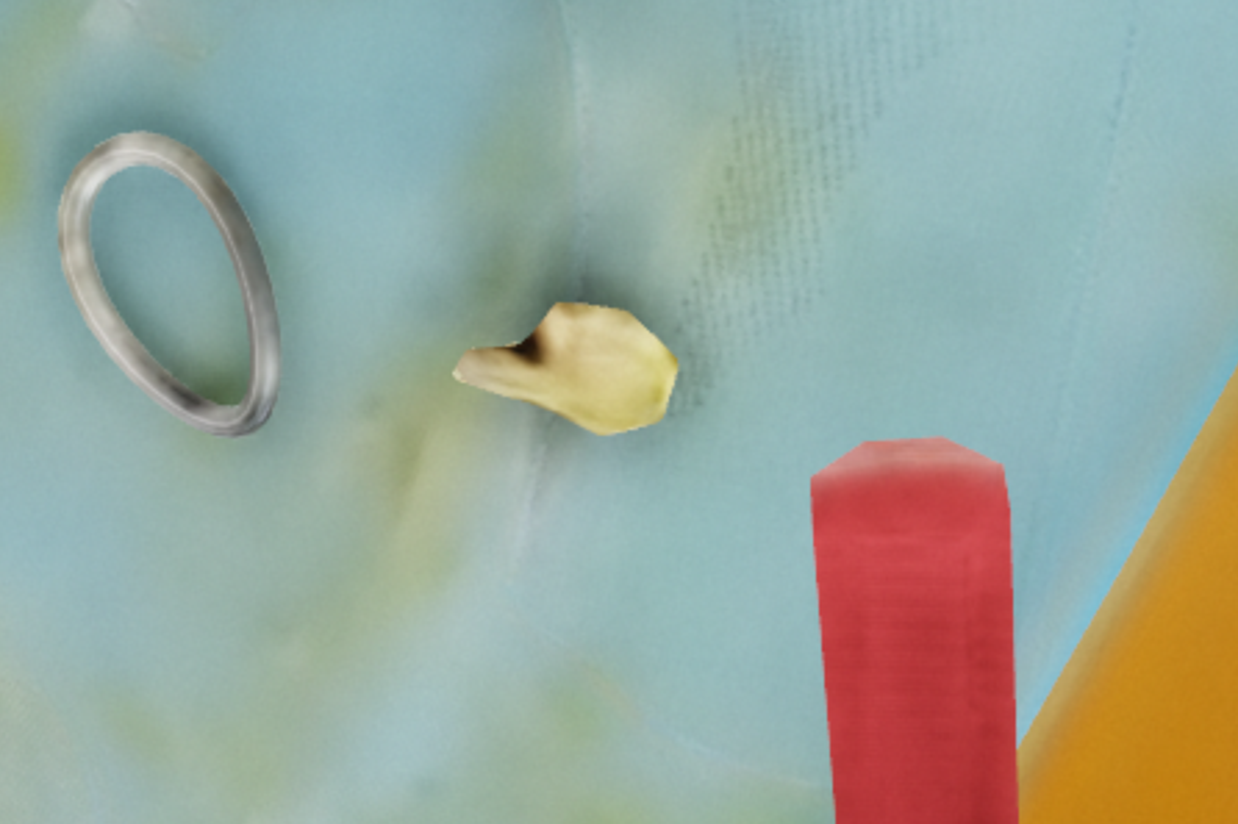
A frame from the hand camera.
**Question:** longest dimension the ring
Use centimetres.
**Answer:** 3.0

